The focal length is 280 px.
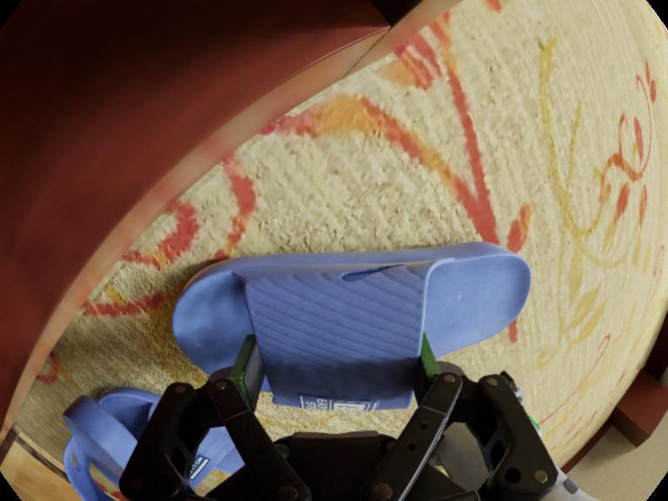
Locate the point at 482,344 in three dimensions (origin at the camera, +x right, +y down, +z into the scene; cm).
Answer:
(17.5, 11.1, 28.1)

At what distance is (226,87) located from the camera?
80 millimetres

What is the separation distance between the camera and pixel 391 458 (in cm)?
6.4

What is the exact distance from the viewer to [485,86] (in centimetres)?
18.6

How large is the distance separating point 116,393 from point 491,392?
0.307m

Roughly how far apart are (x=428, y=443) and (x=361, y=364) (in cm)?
6.0

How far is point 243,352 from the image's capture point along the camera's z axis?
125 millimetres

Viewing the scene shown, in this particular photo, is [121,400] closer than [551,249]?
Yes

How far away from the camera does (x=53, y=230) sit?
76 mm

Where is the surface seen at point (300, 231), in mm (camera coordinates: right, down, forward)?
(-24, -13, 193)

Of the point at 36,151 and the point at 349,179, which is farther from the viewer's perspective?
the point at 349,179

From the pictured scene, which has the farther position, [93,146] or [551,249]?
[551,249]

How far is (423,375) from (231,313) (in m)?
0.121

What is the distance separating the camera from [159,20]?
63 mm

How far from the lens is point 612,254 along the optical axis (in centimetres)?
32.6

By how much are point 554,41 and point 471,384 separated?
1.225 feet

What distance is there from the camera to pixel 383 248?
21.1 cm
